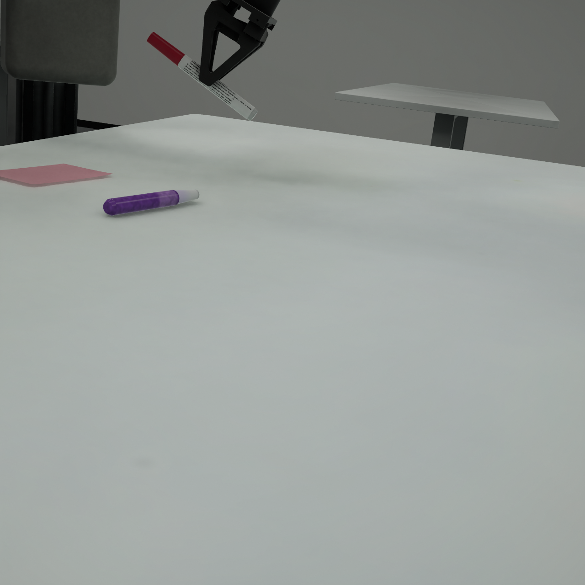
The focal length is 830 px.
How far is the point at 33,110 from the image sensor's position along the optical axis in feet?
4.534

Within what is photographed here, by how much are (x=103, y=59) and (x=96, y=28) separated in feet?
0.154

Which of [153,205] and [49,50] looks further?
[49,50]

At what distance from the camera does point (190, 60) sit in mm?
954

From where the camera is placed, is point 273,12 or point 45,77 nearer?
point 273,12

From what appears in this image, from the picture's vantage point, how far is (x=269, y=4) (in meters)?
0.919

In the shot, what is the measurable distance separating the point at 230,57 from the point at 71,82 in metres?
0.460

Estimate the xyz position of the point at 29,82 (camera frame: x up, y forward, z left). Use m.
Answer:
(0.344, 1.365, 0.432)

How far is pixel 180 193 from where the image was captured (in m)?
0.823

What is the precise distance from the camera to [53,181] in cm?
86.4

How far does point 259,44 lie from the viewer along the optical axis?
927 mm

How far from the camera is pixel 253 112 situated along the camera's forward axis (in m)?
0.963

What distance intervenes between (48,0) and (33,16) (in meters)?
0.033

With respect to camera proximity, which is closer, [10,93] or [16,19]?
[16,19]

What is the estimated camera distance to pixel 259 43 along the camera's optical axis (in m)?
0.923

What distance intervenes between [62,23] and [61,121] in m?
0.209

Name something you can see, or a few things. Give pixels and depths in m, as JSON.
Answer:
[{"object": "pink paper rectangle", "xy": [30, 172], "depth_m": 0.894}, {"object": "purple glue pen", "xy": [158, 202], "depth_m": 0.795}, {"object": "white marker", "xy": [219, 91], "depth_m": 0.958}, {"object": "red cylinder", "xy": [164, 48], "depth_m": 0.950}]

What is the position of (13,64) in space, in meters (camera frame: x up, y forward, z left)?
(0.340, 1.242, 0.416)
